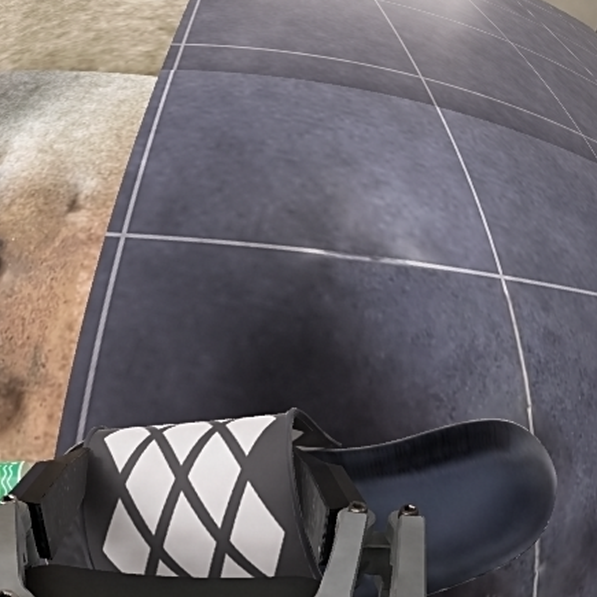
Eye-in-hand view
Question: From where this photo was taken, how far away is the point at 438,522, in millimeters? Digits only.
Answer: 185

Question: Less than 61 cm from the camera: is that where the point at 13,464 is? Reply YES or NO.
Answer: YES

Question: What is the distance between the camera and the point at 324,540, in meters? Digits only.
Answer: 0.101

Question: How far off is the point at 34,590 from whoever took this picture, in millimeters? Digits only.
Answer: 52

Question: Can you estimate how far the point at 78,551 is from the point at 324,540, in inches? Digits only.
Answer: 5.0

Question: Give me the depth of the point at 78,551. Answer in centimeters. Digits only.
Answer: 14.7

